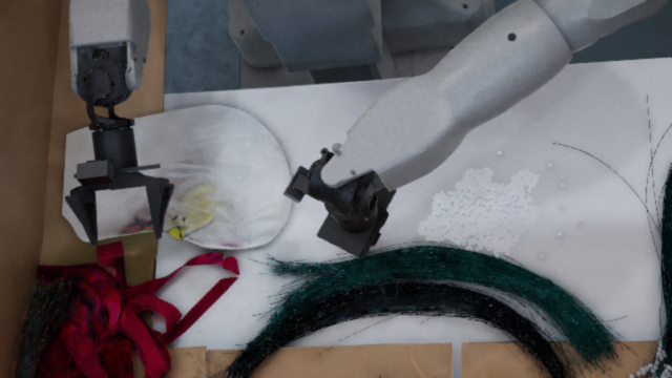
### Using depth, how far is the spot at (454, 318) from the spot at (646, 170) in m? Reply in plain English.
They're about 0.34 m apart.

### Using depth, how far is the spot at (106, 57) from the spot at (43, 287) in m? Reply in plain English.
They're about 0.39 m apart.

### Using depth, how far is the spot at (329, 20) from the spot at (587, 90) in m? Reply in plain English.
They're about 0.42 m apart.

### Depth reading at the spot at (106, 57) in m? Reply in plain English.
Roughly 1.74 m from the viewpoint.

### camera to the spot at (587, 90) distance pls
(in m) Reply in plain English.
1.85 m.

